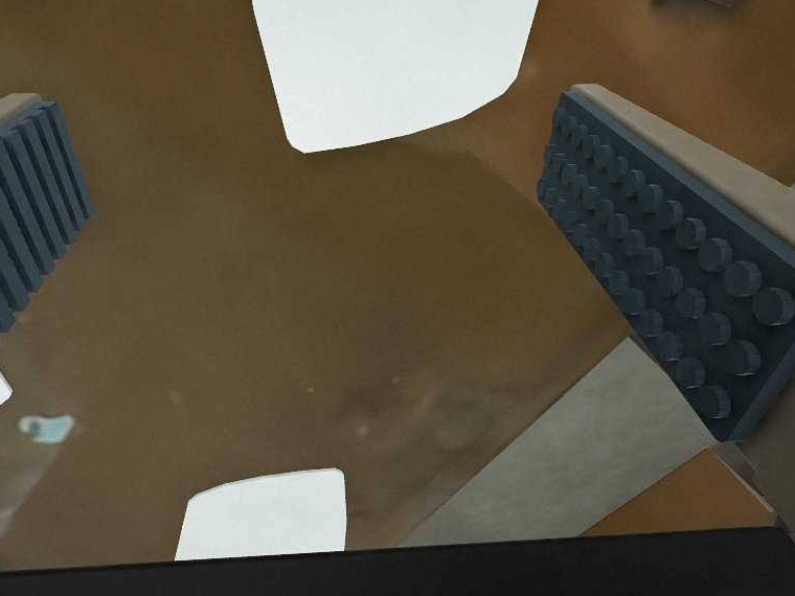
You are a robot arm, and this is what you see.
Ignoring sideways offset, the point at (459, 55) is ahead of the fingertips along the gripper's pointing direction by 0.025 meters.
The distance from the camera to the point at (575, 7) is 0.115 meters.
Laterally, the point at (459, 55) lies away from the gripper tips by 0.032 meters right.
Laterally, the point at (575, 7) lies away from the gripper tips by 0.059 meters right.
